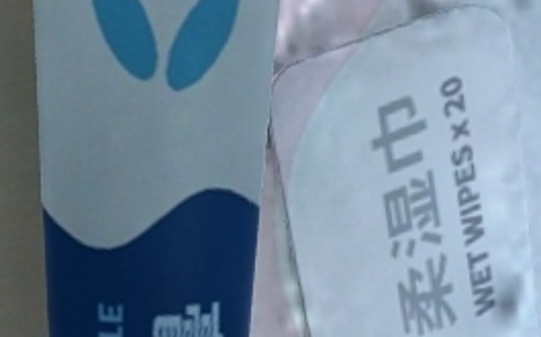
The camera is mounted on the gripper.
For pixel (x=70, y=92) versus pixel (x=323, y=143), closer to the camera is pixel (x=70, y=92).
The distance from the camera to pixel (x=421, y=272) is twenty-one centimetres.
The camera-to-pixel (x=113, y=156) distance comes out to fourteen centimetres.
